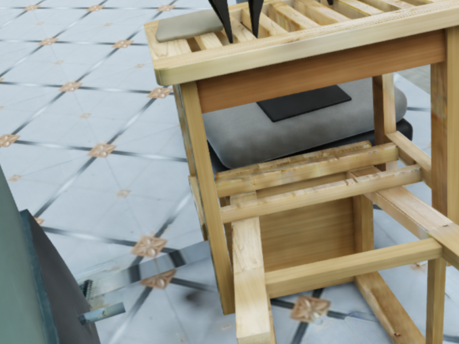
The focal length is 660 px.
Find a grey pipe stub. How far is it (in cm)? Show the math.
Pixel: (96, 315)
Edges: (79, 321), (124, 306)
Apparent size = √((124 - 79)² + (321 - 306)²) = 47 px
Real size ≈ 8.7 cm
Distance from the camera = focal length · real size / apparent size = 660 · 8.7 / 47 = 122.2 cm
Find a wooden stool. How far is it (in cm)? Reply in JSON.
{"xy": [307, 28], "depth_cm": 94.8}
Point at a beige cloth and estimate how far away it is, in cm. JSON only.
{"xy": [189, 25], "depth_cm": 107.5}
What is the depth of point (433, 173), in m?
1.096
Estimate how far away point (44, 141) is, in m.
2.046
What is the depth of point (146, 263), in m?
1.510
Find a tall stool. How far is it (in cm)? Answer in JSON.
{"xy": [275, 253], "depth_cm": 140.5}
